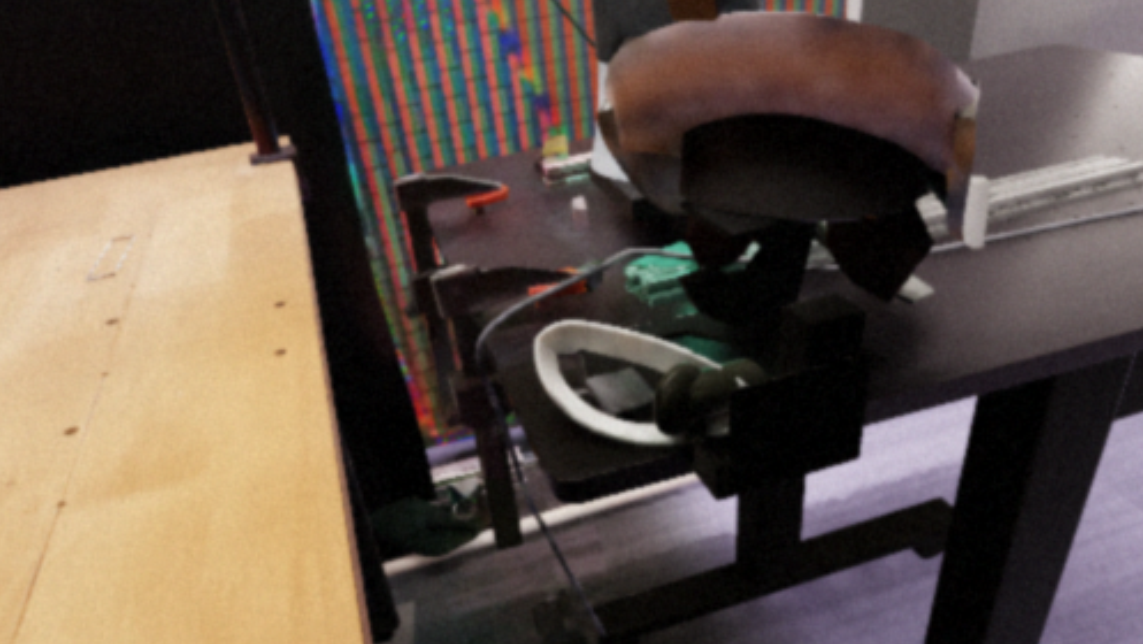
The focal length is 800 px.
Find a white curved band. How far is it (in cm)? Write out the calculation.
Pixel: (702, 410)
Edge pixels: (629, 443), (655, 338)
Apparent span = sqrt((655 - 629)**2 + (443 - 338)**2) = 108 px
Real span ~ 5.8 cm
Distance = focal length * real span / apparent span = 800 * 5.8 / 108 = 43.0 cm
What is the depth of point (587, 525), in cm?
163.2
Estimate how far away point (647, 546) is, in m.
1.562
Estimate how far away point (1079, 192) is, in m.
0.633
